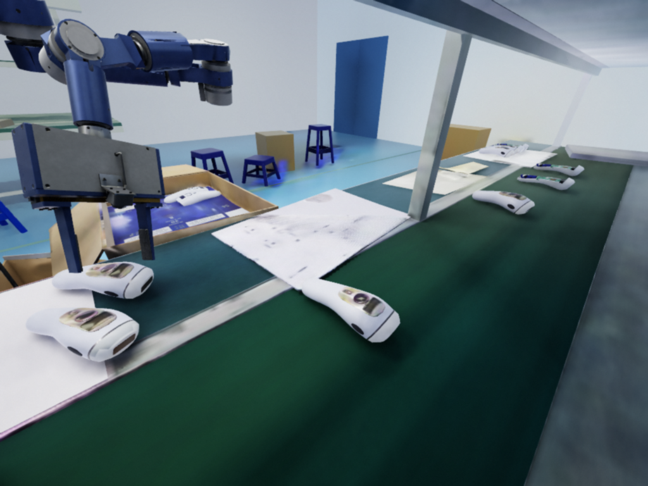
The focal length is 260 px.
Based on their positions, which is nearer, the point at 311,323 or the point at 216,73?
the point at 311,323

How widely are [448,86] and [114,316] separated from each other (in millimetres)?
790

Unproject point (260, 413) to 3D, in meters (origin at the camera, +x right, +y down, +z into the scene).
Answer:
(-0.078, 0.208, 0.317)

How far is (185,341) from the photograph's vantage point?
0.399m

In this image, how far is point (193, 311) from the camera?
17.98 inches

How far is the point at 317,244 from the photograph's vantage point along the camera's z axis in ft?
2.127

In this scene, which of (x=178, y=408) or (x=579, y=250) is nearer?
(x=178, y=408)

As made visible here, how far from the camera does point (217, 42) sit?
0.566 meters

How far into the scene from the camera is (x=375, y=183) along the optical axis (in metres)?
1.092

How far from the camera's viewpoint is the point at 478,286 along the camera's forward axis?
53.2cm

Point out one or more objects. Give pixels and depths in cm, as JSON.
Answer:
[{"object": "white elongated casing", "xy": [190, 197], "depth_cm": 102.3}]

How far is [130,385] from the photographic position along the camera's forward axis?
1.129 ft

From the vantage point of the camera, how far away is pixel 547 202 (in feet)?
3.115

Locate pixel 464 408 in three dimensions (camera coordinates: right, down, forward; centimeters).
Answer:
(17.6, 20.8, 32.6)

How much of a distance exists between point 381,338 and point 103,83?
0.541 m

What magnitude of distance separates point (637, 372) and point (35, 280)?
222.5 centimetres

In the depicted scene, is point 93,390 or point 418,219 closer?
point 93,390

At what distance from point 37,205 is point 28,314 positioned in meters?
0.252
